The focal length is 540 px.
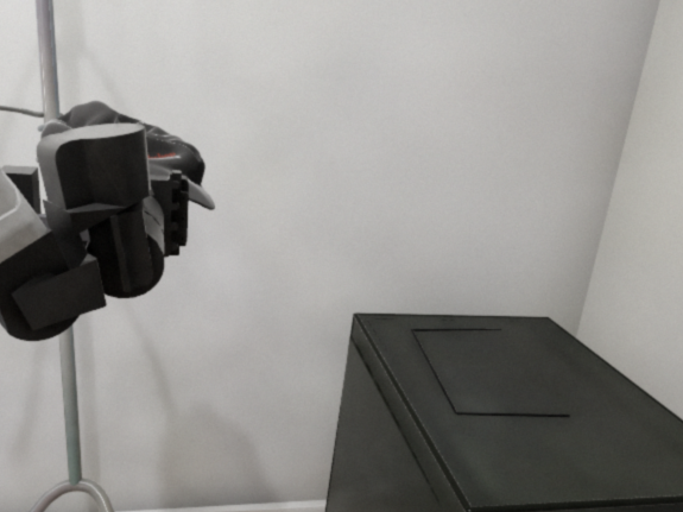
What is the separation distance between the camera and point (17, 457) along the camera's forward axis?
4.235 feet

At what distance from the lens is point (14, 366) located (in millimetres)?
1221

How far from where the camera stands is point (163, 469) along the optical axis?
1396 millimetres

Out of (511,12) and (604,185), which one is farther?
(604,185)

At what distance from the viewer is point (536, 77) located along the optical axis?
1.305 metres

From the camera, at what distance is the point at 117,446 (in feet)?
4.410

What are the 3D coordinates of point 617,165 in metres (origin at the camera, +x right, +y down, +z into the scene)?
(0.697, -0.230, 1.429)

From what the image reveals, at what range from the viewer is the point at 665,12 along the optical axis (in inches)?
51.27

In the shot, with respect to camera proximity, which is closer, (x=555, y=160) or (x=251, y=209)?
(x=251, y=209)

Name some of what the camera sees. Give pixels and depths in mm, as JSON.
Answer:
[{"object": "gray rod", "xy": [65, 368], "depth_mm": 1094}]

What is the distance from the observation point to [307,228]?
128.6cm

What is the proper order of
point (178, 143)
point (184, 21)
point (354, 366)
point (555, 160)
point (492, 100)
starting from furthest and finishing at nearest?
point (555, 160) → point (492, 100) → point (354, 366) → point (184, 21) → point (178, 143)

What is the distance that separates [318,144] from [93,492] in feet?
3.088

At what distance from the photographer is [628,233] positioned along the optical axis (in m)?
1.393

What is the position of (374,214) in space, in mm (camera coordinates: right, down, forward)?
(78, -101, 1315)

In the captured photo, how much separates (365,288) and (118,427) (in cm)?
71.7

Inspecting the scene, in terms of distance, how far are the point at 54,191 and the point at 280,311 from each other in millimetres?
1002

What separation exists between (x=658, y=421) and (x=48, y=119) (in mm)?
1198
